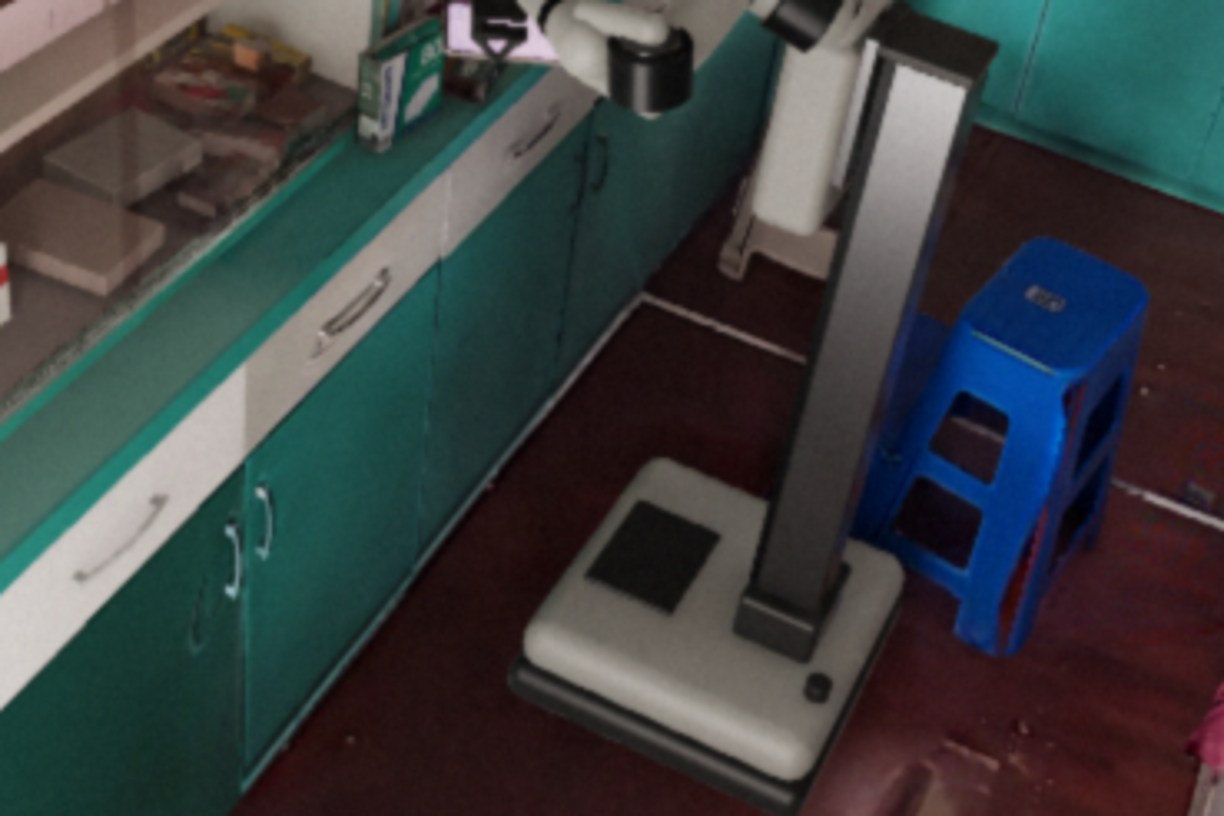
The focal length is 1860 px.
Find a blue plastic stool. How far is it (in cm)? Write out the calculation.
Position in the image: (1013, 346)
Endpoints: (955, 596), (1062, 242)
Size in the image = sqrt((1062 - 955)^2 + (596 - 242)^2) = 370 px
Actual size: about 62.0 cm
Depth = focal length * actual size / size in the image = 1860 * 62.0 / 370 = 311.7 cm
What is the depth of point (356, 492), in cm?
263.0
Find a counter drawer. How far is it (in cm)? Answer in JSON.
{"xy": [213, 446], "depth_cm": 214.0}
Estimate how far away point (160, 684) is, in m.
2.23
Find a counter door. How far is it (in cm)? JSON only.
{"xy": [147, 665], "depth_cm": 218.0}
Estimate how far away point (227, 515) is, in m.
2.24
